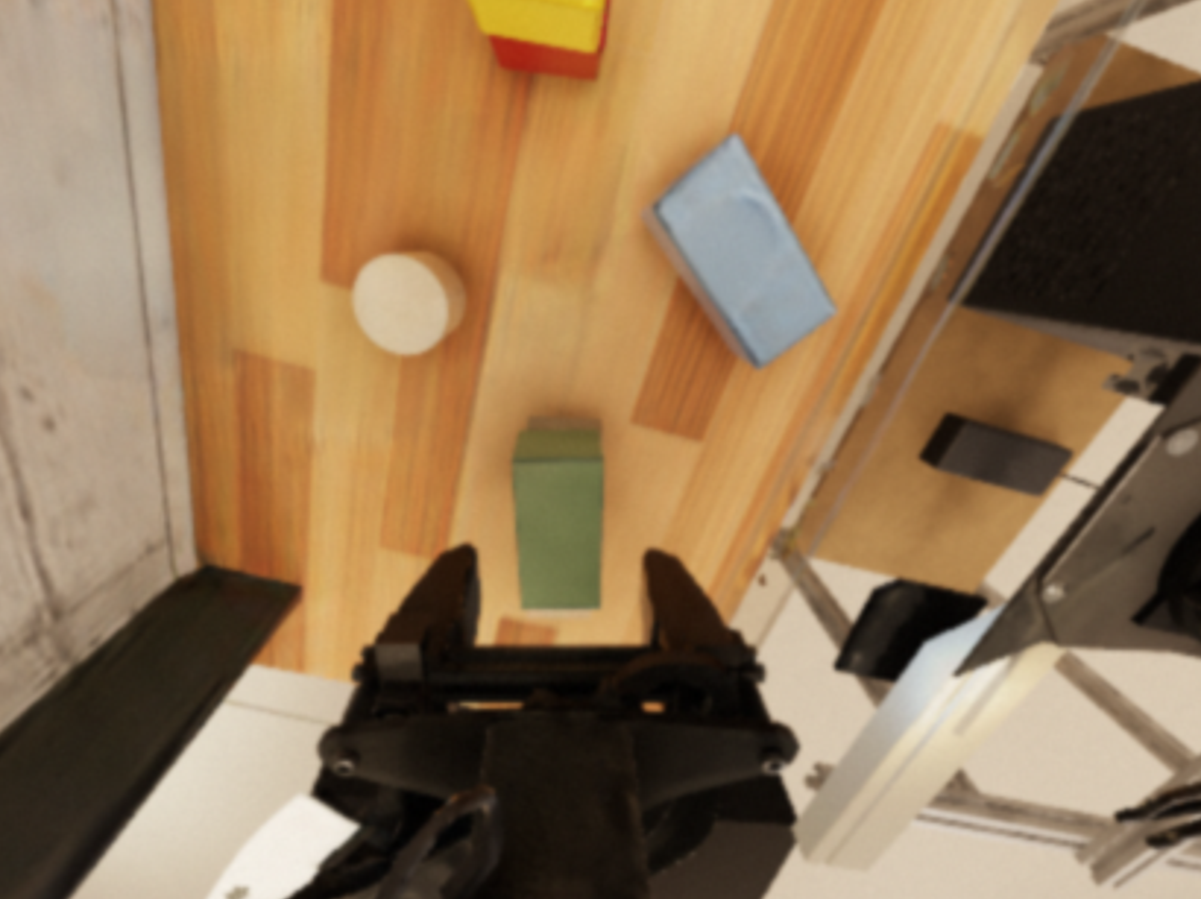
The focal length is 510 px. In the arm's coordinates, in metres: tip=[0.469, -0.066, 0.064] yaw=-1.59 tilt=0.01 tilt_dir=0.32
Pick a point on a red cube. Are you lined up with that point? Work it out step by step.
Red cube: at (534, 54)
Where the gripper would land: (560, 551)
Gap right in the image ≈ -0.007 m
Gap up in the image ≈ 0.139 m
Image right, in the arm's axes = (cos(yaw), sin(yaw)) = (cos(-1.59), sin(-1.59)) = (-0.019, -1.000)
Image up, in the arm's axes = (-sin(yaw), cos(yaw)) = (1.000, -0.019)
Move = gap right × image right + gap up × image up = -0.007 × (-0.019, -1.000) + 0.139 × (1.000, -0.019) = (0.139, 0.004) m
New position = tip + move = (0.469, -0.066) + (0.139, 0.004) = (0.608, -0.062) m
Distance to move = √(0.139² + 0.004²) = 0.139 m
Lined up (within 0.02 m)? 0.139 ≥ 0.02, so no
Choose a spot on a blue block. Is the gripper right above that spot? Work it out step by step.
Blue block: at (736, 241)
Where the gripper would land: (560, 551)
Gap right in the image ≈ 0.050 m
Gap up in the image ≈ 0.095 m
Image right, in the arm's axes = (cos(yaw), sin(yaw)) = (cos(-1.59), sin(-1.59)) = (-0.019, -1.000)
Image up, in the arm's axes = (-sin(yaw), cos(yaw)) = (1.000, -0.019)
Move = gap right × image right + gap up × image up = 0.050 × (-0.019, -1.000) + 0.095 × (1.000, -0.019) = (0.094, -0.052) m
New position = tip + move = (0.469, -0.066) + (0.094, -0.052) = (0.563, -0.118) m
Distance to move = √(0.094² + (-0.052)²) = 0.107 m
Lined up (within 0.02 m)? 0.107 ≥ 0.02, so no
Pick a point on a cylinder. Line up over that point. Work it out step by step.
Cylinder: at (388, 308)
Where the gripper would land: (560, 551)
Gap right in the image ≈ -0.051 m
Gap up in the image ≈ 0.077 m
Image right, in the arm's axes = (cos(yaw), sin(yaw)) = (cos(-1.59), sin(-1.59)) = (-0.019, -1.000)
Image up, in the arm's axes = (-sin(yaw), cos(yaw)) = (1.000, -0.019)
Move = gap right × image right + gap up × image up = -0.051 × (-0.019, -1.000) + 0.077 × (1.000, -0.019) = (0.078, 0.050) m
New position = tip + move = (0.469, -0.066) + (0.078, 0.050) = (0.547, -0.016) m
Distance to move = √(0.078² + 0.050²) = 0.093 m
Lined up already (within 0.02 m)? 0.093 ≥ 0.02, so no
